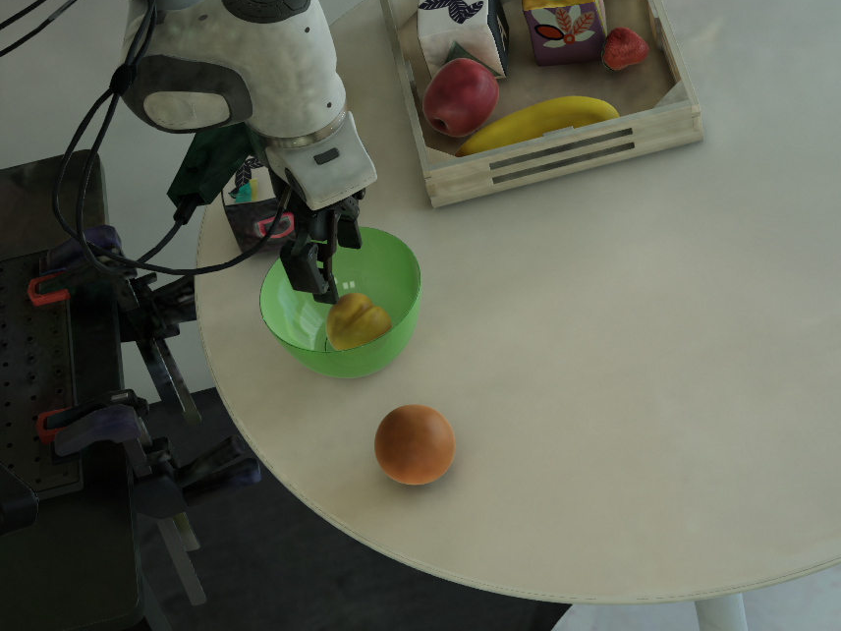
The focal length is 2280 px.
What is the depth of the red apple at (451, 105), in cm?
233.8
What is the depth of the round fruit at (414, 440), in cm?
205.2
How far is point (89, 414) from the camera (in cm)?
211.1
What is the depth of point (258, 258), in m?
2.267
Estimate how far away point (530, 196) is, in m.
2.281
